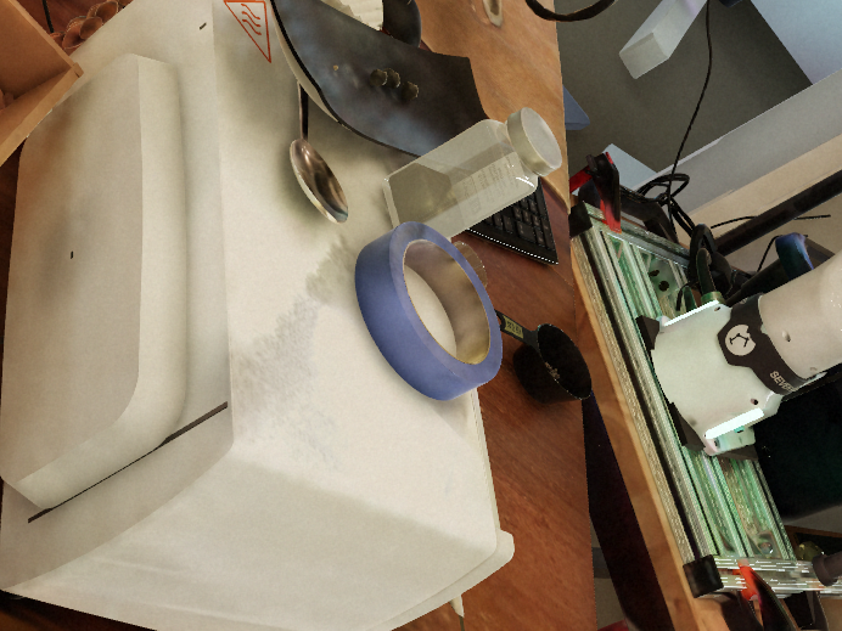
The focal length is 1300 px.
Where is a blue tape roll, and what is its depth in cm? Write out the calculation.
Position in the image: (444, 370)
Edges: (382, 235), (473, 388)
Apparent span = √((473 - 382)² + (388 - 235)²) = 178 px
Actual span ≈ 10.3 cm
Distance = focal length × actual span / apparent span = 1300 × 10.3 / 178 = 75.2 cm
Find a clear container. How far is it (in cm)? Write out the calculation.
Position in the image: (481, 190)
Edges: (435, 148), (476, 222)
Apparent span = √((476 - 435)² + (222 - 148)²) = 85 px
Actual span ≈ 5.4 cm
Distance = focal length × actual span / apparent span = 1300 × 5.4 / 85 = 82.6 cm
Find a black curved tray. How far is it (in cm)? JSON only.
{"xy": [303, 21], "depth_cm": 78.6}
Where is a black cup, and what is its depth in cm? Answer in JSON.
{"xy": [560, 343], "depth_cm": 133.3}
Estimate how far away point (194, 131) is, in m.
0.730
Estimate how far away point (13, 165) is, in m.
0.877
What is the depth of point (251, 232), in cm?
69.0
